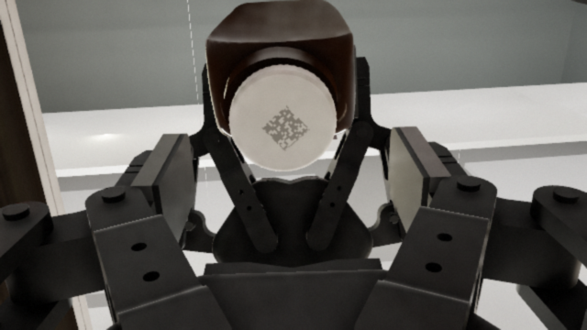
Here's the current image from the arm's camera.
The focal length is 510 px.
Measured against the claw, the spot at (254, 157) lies left.
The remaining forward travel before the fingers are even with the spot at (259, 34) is 7 centimeters.
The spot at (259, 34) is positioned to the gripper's left.
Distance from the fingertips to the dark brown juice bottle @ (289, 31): 8 centimeters.
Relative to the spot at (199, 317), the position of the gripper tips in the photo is higher.
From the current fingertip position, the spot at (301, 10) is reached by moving 1 centimeter to the right, 3 centimeters up and 13 centimeters forward.
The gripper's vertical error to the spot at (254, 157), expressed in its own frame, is 1 centimeter down.
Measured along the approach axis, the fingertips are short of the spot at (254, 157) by 3 centimeters.
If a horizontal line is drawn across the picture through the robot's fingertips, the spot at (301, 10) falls above it.
